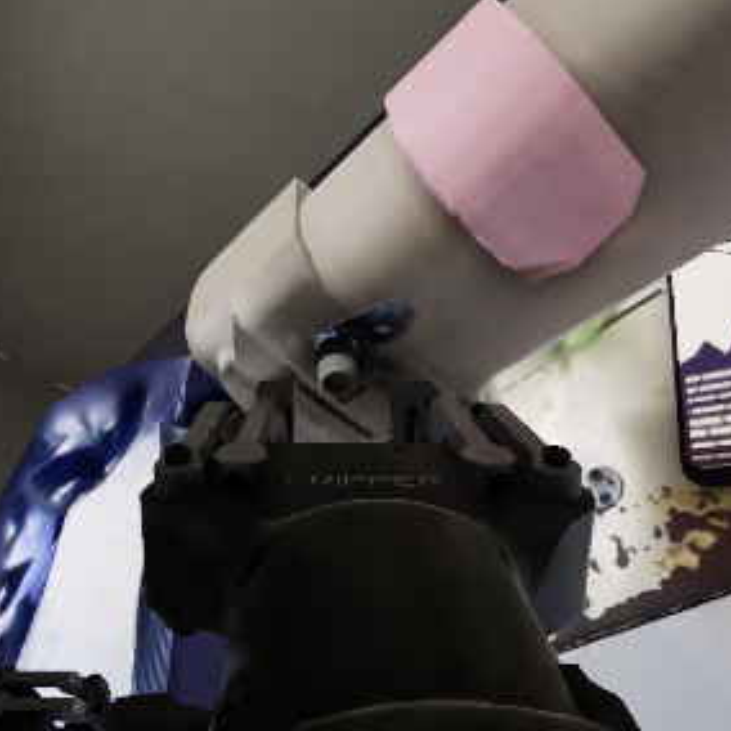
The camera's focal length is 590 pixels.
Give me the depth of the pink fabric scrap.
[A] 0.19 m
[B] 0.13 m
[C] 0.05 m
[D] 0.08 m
[A]

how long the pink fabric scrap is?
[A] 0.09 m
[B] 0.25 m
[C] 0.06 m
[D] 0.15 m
[A]

